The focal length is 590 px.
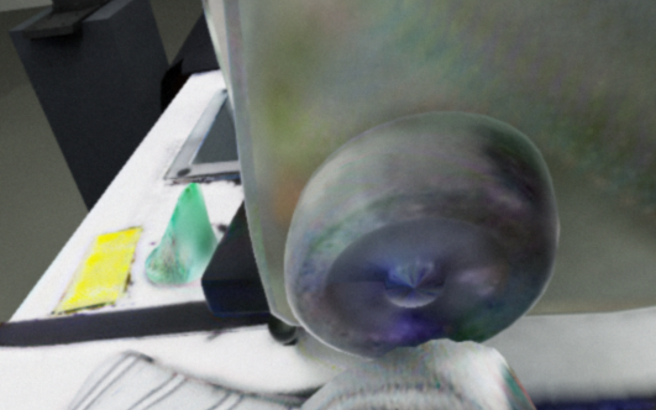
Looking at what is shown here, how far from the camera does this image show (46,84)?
31.53 inches

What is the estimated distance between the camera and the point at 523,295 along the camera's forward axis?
6.07 inches

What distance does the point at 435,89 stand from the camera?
0.514 feet

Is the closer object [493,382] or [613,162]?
[493,382]

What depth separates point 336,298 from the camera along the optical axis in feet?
0.541

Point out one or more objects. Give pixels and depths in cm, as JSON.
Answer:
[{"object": "grey rounded disc", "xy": [467, 203], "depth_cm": 13.8}, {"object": "green thread cone", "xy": [187, 230], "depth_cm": 26.0}, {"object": "yellow label", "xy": [100, 279], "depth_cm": 28.3}]

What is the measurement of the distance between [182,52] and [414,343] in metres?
0.460

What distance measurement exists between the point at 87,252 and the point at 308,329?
17.9 centimetres

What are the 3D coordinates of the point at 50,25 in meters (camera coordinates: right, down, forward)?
(-0.347, -0.224, 0.735)

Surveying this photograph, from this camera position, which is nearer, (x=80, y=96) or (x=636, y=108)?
(x=636, y=108)

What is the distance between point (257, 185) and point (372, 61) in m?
0.051

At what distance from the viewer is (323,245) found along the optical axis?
0.149 meters

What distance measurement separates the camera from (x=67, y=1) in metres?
0.774

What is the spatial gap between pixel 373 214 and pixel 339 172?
0.019 meters

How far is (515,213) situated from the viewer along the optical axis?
140 mm

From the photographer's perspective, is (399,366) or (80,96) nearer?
(399,366)

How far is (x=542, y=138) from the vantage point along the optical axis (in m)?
0.165

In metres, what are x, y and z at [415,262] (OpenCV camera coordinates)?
(0.023, 0.015, 0.153)
